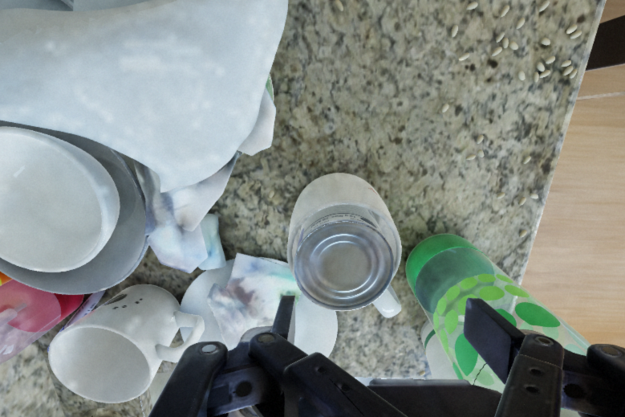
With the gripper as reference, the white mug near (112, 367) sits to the left.
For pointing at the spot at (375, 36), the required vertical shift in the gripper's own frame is up.
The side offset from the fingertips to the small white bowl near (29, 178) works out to 0.315 m left.
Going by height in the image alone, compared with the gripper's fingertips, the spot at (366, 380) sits lower.
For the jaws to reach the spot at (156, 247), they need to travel 0.177 m left, 0.003 m up and 0.103 m forward.
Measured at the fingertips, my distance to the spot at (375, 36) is 0.241 m.
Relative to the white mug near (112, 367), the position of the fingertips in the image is higher.
